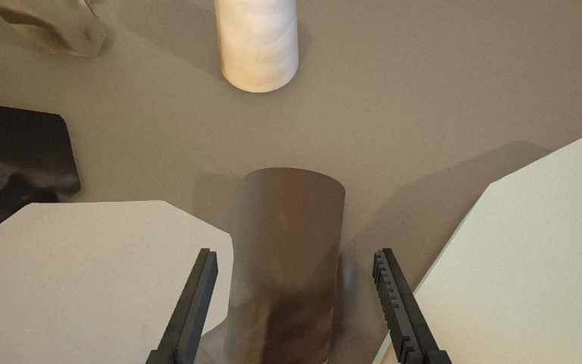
Query: Checking: how far is pixel x=22, y=139 from the brown thread spool at pixel x=286, y=301?
Result: The distance of pixel x=22, y=139 from the brown thread spool at pixel x=286, y=301 is about 20 centimeters.
Query: Less than 11 centimeters between the lens and pixel x=283, y=63? Write 1 for yes and 0 for no.
Result: 0
Query: Pixel x=283, y=63 to pixel x=32, y=200, how far?
Result: Taking depth into account, pixel x=283, y=63 and pixel x=32, y=200 are 17 centimeters apart.
